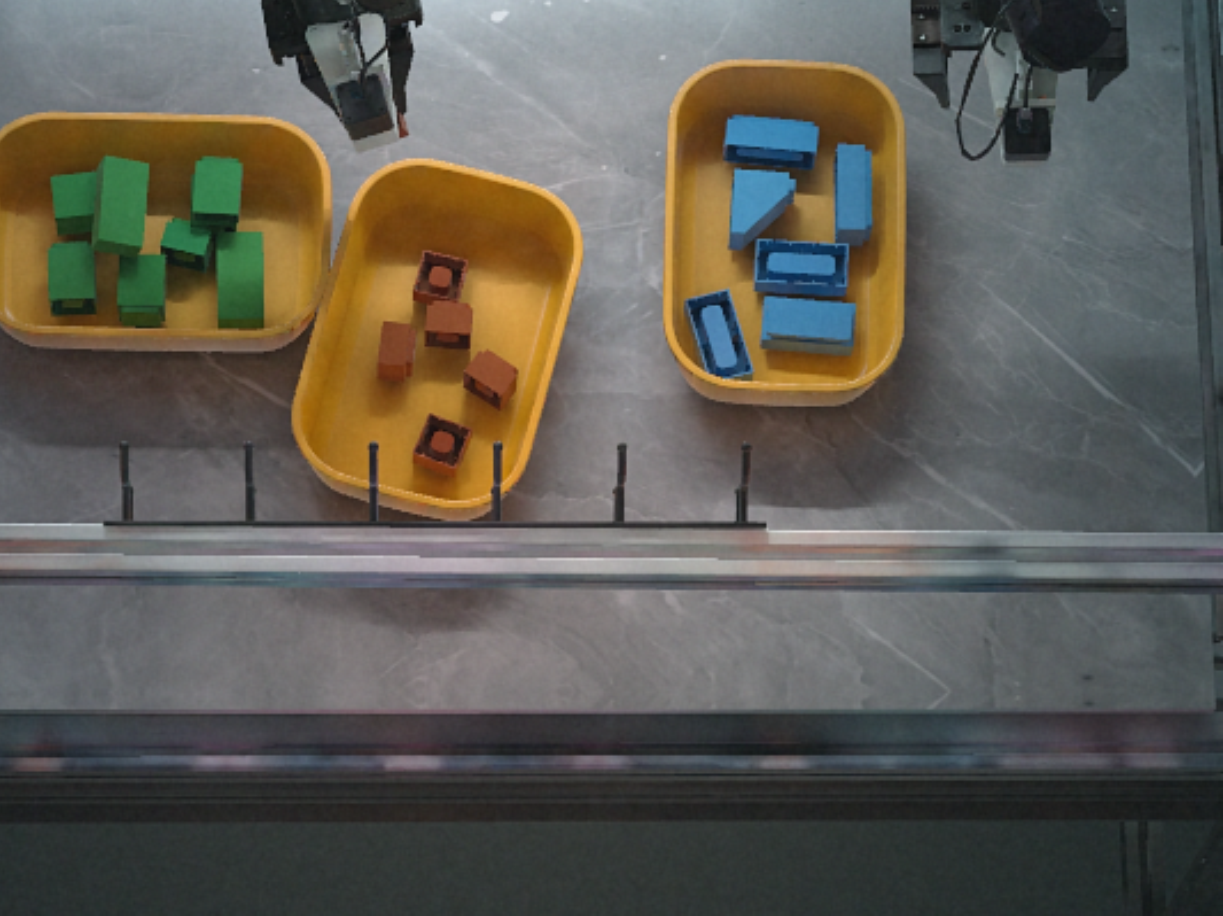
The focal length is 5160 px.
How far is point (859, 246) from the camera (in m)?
3.612
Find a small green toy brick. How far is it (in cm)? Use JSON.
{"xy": [180, 253], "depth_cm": 357.8}
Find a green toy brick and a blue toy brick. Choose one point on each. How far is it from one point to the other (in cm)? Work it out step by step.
Green toy brick: pixel (138, 278), depth ≈ 355.9 cm
Blue toy brick: pixel (801, 143), depth ≈ 360.3 cm
Gap in the image plane ≈ 47.0 cm
Depth gap = 360.3 - 355.9 = 4.4 cm
Total distance = sqrt(gap in the image plane^2 + depth gap^2) = sqrt(47.0^2 + 4.4^2) = 47.2 cm
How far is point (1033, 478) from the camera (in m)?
3.559
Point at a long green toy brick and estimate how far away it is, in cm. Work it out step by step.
Pixel: (246, 276)
Edges: (239, 232), (239, 328)
Span in the image = 328 - 232 = 96 px
Real span ≈ 6.8 cm
Distance = focal length * real span / span in the image = 5160 * 6.8 / 96 = 365.5 cm
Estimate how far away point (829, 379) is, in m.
3.578
